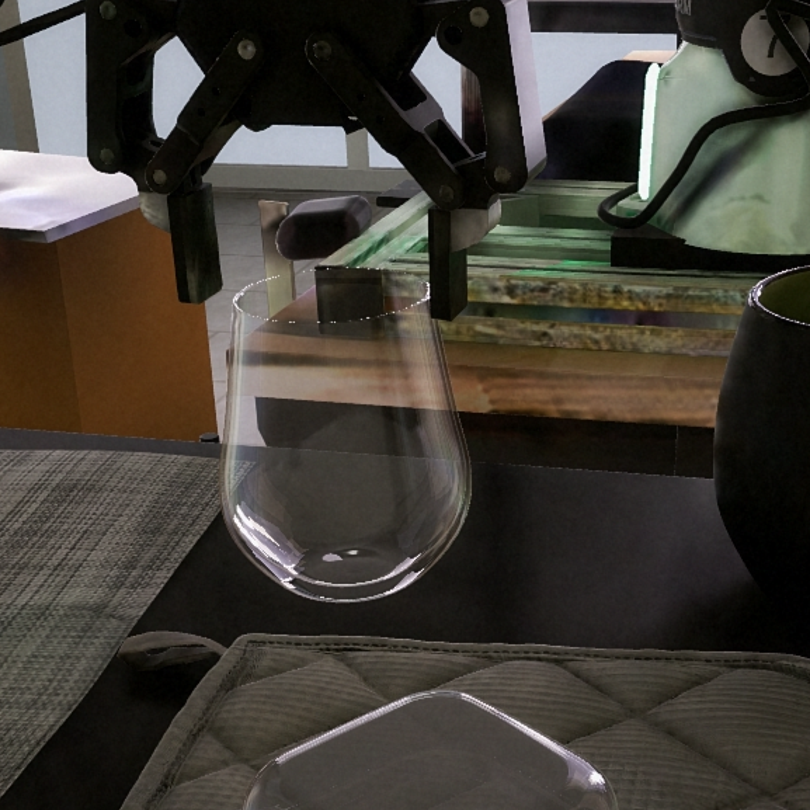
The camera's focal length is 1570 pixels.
> How wide is the clear stemless glass, for grasping purposes? Roughly is fine.
0.08m wide.
> What's the real length of the clear stemless glass, longest dimension? Roughly is fine.
close to 0.12m
> How much distance separates the camera from the clear stemless glass? Roughly is fine.
The camera is 0.51m from the clear stemless glass.
